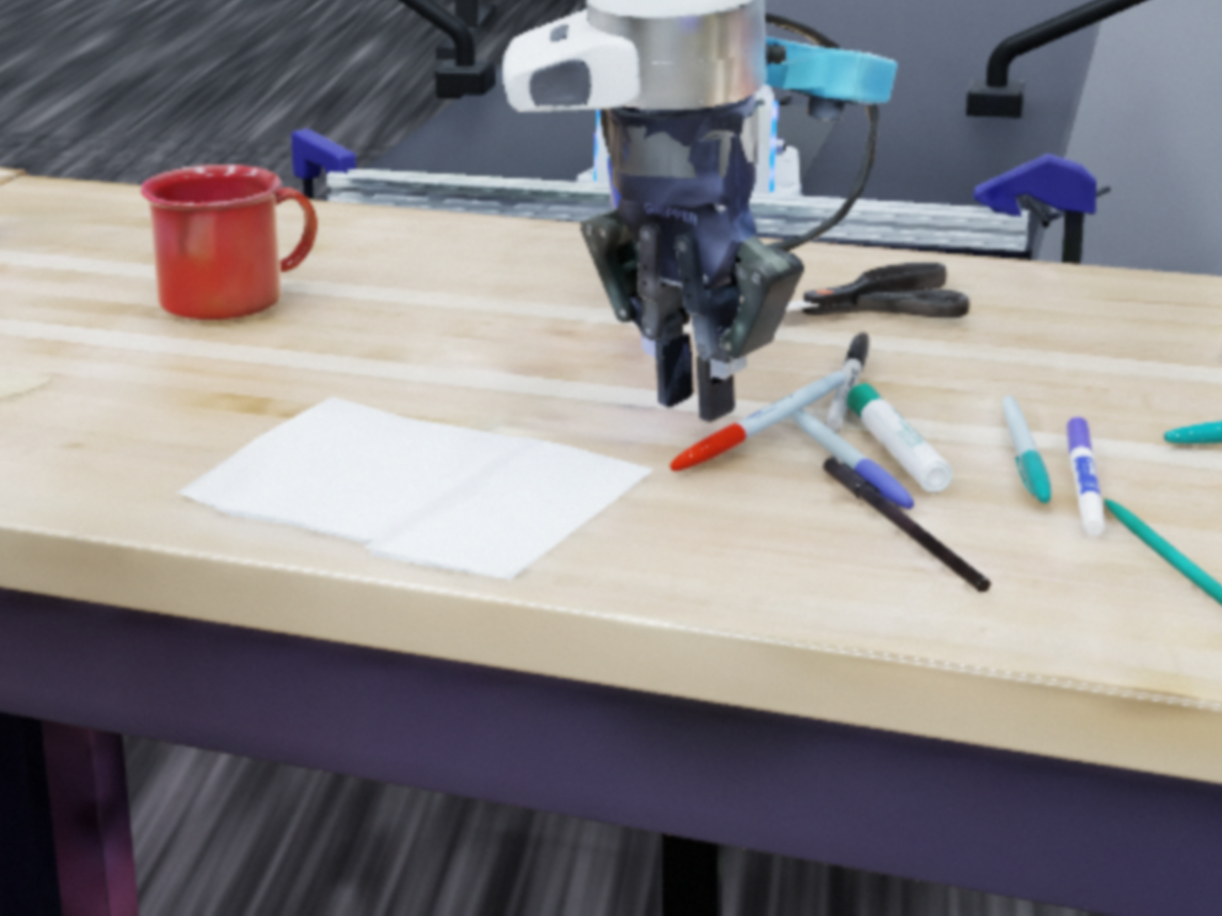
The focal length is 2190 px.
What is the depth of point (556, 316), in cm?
140.1
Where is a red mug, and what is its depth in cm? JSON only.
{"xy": [215, 275], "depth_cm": 139.1}
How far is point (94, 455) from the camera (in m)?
1.20
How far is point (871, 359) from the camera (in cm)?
131.2
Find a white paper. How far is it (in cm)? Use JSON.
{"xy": [476, 501], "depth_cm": 112.4}
